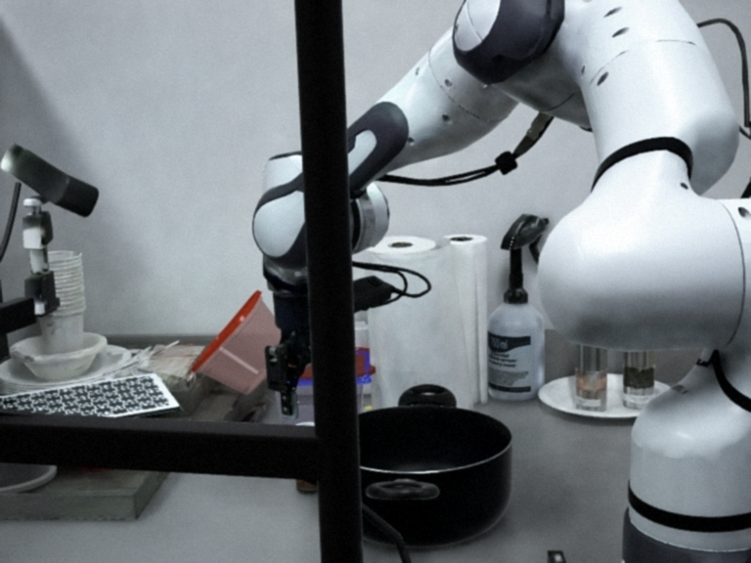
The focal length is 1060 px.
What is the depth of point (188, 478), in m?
1.512
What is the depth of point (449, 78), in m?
1.097
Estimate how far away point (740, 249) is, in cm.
72.6
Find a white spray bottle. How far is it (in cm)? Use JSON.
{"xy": [526, 348], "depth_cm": 176.7}
